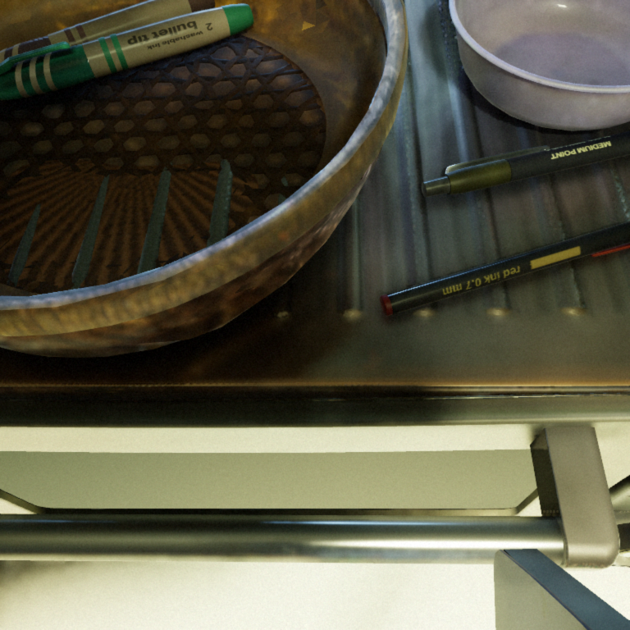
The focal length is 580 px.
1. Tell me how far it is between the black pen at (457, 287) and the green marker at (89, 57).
214 millimeters
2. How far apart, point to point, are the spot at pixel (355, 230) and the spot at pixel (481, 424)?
96 millimeters
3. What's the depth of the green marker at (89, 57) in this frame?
290 millimeters
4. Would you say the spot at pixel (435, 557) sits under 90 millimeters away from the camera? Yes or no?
no
